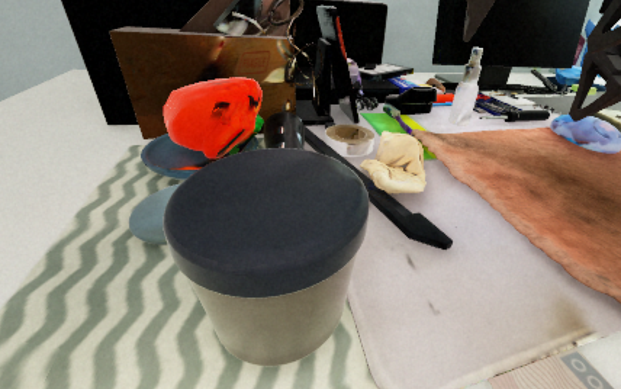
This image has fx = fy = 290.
Checking the tumbler at (238,328) against the light blue mouse at (599,140), the one with less depth is the tumbler.
From the camera's viewpoint, the farther of pixel (173,218) and the tape roll at (359,141) is the tape roll at (359,141).
In camera coordinates, pixel (563,177) has a depth of 0.252m.
Pixel (618,230) sits 0.190m from the camera.
In the real scene, the tumbler at (238,328) and the light blue mouse at (599,140) are separated by 0.435m, point to point.
The picture puts pixel (140,96) at a depth of 0.316m.
